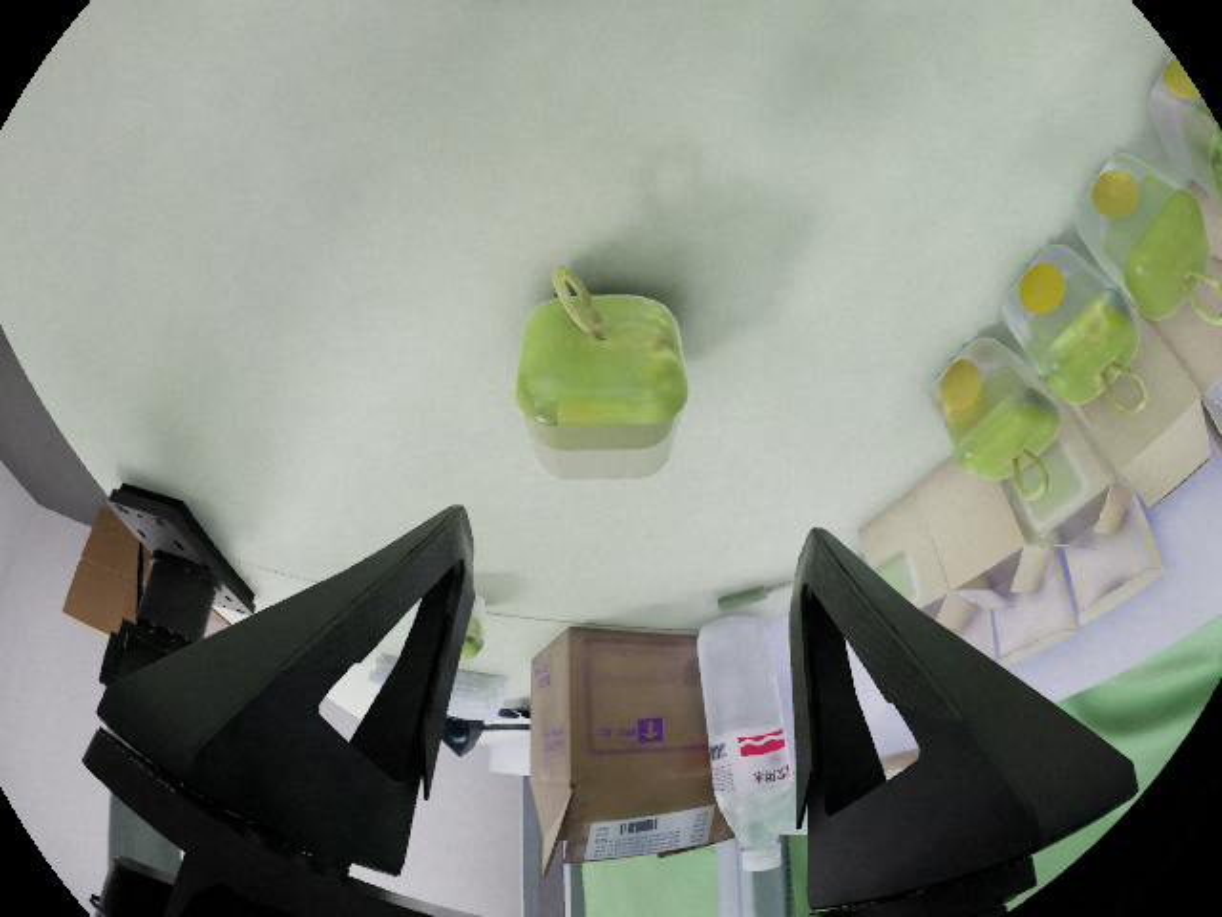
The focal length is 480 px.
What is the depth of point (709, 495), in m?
0.232
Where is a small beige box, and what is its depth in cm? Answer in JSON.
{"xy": [1012, 574], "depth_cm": 19.6}
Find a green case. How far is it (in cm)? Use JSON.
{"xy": [629, 383], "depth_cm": 11.4}
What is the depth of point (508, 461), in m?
0.206
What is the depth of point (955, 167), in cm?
9.7
